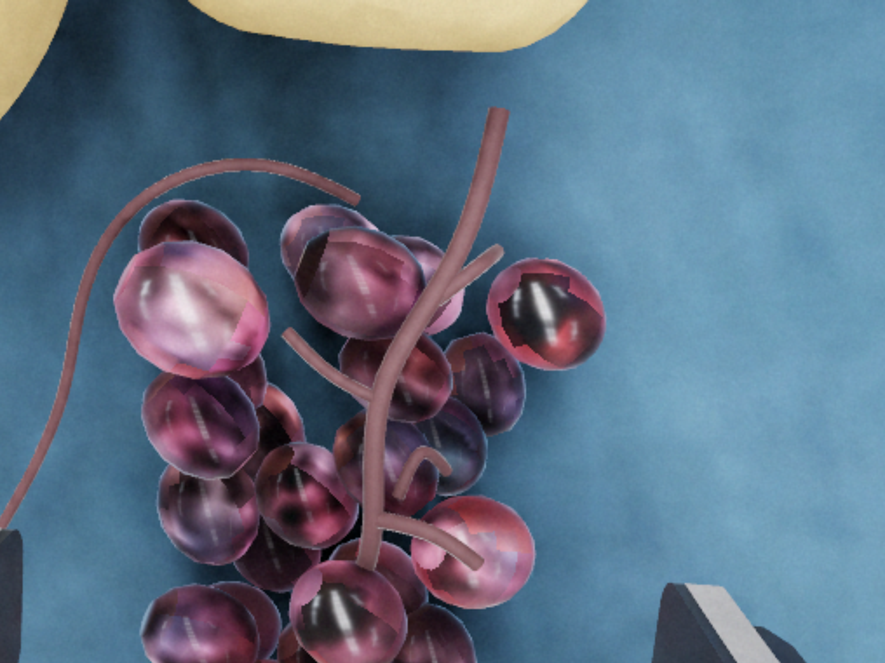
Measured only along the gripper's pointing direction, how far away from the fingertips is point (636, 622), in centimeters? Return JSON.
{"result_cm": 5.8}
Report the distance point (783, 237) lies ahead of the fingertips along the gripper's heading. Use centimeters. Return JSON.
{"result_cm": 5.7}
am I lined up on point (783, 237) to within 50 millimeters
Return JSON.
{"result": false}
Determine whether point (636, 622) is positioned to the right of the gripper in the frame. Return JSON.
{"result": true}
